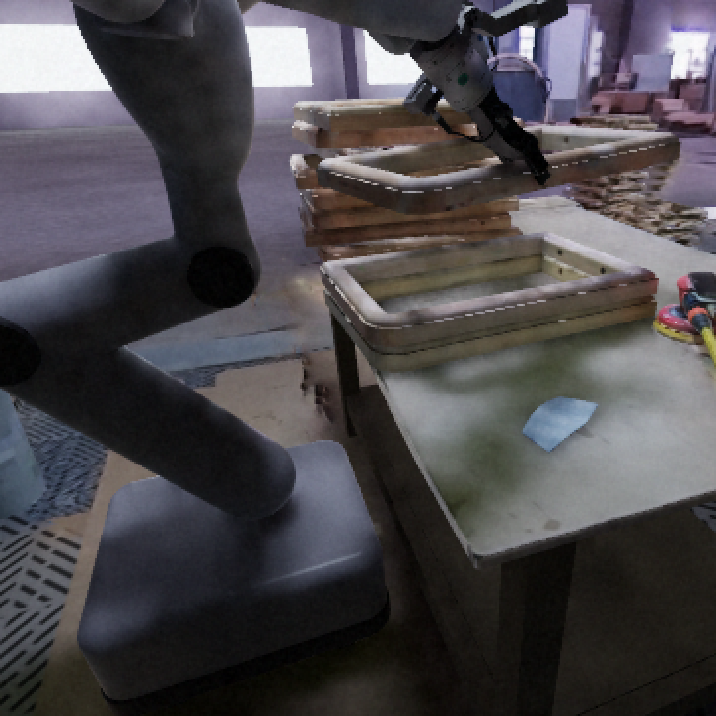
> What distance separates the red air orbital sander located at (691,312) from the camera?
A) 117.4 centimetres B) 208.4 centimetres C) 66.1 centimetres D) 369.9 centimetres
C)
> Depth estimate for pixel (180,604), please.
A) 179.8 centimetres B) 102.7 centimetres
B)
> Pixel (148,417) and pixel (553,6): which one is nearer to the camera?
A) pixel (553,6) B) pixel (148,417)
A)
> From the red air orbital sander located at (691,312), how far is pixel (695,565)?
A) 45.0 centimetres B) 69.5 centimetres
B)
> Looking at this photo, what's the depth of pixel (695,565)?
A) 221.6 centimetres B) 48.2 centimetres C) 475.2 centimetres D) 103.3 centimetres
D)
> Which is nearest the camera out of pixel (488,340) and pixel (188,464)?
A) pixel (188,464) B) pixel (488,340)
B)
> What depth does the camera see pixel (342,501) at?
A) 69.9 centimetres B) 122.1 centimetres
B)
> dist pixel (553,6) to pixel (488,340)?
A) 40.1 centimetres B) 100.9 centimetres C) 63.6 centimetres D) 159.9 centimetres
A)
